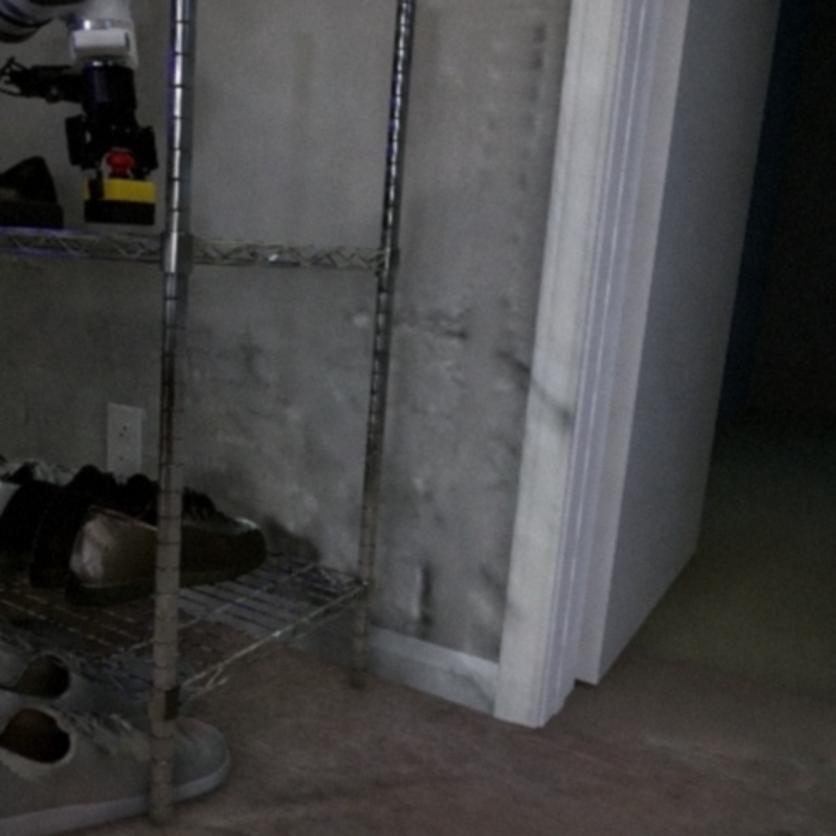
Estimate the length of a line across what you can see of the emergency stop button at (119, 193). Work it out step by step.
Physical size: about 9.6 cm
Edges: (119, 153), (119, 223)
Size in the image = 223 - 153 = 70 px
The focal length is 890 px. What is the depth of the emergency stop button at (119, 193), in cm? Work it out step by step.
Depth = focal length * physical size / size in the image = 890 * 9.6 / 70 = 122.1 cm
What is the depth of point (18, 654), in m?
1.138
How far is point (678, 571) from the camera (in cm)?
169.7
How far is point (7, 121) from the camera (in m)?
1.518
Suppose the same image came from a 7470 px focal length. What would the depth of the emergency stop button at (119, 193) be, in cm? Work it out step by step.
Depth = focal length * physical size / size in the image = 7470 * 9.6 / 70 = 1024.5 cm
